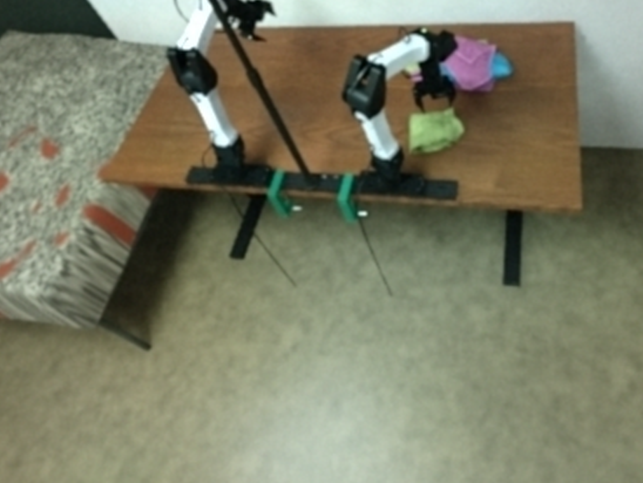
What is the width of the folded green cloth @ (x=427, y=131)? Answer: Probably around 0.17m.
